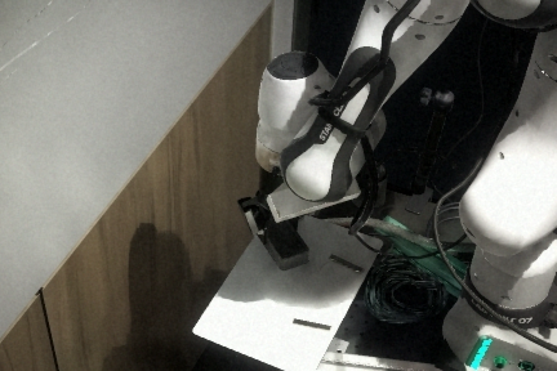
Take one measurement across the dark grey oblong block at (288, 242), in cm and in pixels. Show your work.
Actual size ≈ 5.5 cm
Edge pixels: (271, 255), (299, 235)
Size in the image = √((299 − 271)² + (255 − 235)²) = 34 px
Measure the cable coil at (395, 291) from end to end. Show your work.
Actual size ≈ 12.0 cm
Edge pixels: (370, 275), (433, 315)
Size in the image = √((433 − 370)² + (315 − 275)²) = 75 px
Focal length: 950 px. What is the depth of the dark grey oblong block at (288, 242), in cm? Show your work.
Distance = focal length × actual size / size in the image = 950 × 5.5 / 34 = 153.7 cm
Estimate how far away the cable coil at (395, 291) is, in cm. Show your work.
Distance = focal length × actual size / size in the image = 950 × 12.0 / 75 = 152.0 cm
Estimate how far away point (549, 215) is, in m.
1.12
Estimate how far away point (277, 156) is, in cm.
135.2
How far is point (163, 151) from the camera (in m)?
1.84
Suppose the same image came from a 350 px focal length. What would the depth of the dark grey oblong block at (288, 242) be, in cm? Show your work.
Distance = focal length × actual size / size in the image = 350 × 5.5 / 34 = 56.6 cm
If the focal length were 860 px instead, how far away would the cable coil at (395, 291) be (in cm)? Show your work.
Distance = focal length × actual size / size in the image = 860 × 12.0 / 75 = 137.6 cm
